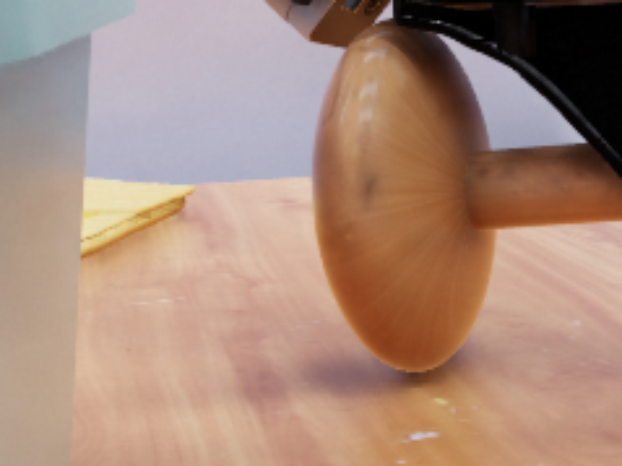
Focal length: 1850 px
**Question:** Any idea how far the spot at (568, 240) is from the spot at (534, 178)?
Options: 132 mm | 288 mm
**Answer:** 288 mm

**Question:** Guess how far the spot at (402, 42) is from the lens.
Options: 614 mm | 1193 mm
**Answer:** 614 mm

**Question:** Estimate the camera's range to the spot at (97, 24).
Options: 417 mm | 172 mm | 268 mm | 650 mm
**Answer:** 417 mm

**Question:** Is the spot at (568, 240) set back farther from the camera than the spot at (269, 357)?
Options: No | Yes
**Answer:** Yes

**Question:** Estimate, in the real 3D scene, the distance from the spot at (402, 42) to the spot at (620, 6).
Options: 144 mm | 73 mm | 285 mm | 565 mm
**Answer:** 73 mm

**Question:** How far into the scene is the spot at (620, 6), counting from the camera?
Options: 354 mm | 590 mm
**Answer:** 590 mm

